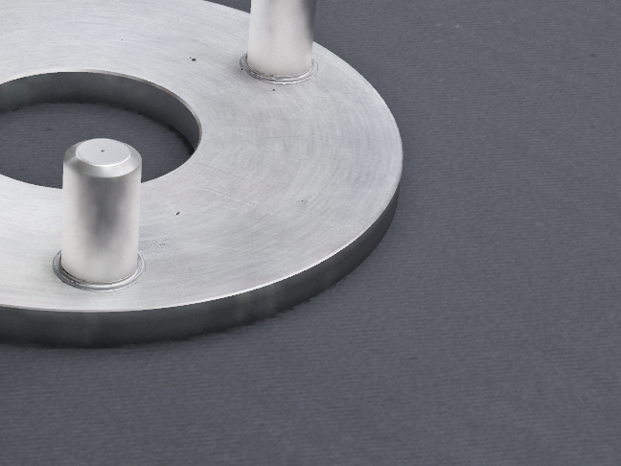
Between the silver carrier plate at (295, 175) and the point at (609, 117), the distance is 8.8cm.
The point at (8, 380) lies at a distance from the point at (518, 308) of about 10.2cm.
The distance between the lens and the silver carrier plate at (295, 175) is 44.2cm.
